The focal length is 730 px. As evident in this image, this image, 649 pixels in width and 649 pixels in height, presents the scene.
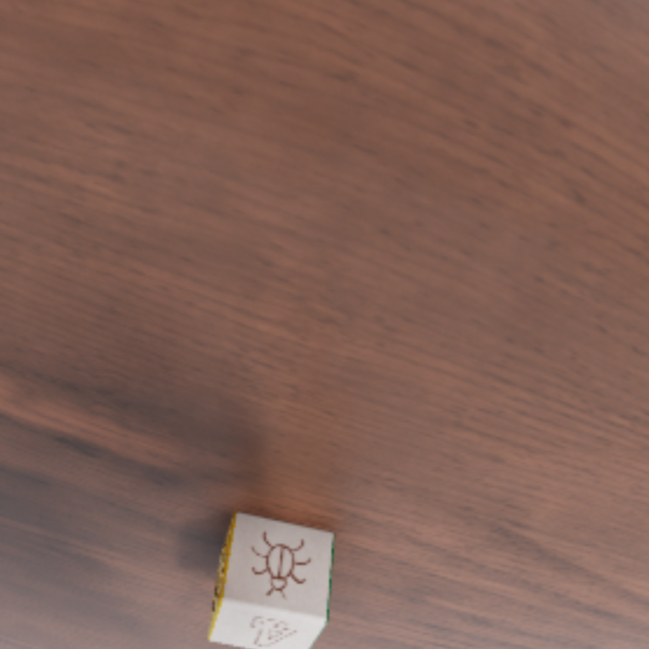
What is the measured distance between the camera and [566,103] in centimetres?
11.4

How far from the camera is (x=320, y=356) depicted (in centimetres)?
16.0

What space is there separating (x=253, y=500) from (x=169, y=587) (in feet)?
0.231

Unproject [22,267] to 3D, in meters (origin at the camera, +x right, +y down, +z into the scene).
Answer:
(-0.066, -0.014, 0.149)

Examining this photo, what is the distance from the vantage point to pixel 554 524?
0.196 m

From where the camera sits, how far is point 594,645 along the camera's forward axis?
25.4cm

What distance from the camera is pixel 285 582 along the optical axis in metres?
0.190

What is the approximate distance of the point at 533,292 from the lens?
0.142 m

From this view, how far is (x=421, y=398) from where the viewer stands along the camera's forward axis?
0.543 ft

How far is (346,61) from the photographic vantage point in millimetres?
114

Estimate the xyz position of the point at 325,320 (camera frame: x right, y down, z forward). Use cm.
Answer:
(0.0, -0.1, 15.3)

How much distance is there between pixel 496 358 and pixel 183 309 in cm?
6.8

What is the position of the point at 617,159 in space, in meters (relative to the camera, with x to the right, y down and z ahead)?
(0.050, -0.030, 0.119)

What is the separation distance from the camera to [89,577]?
0.246 m
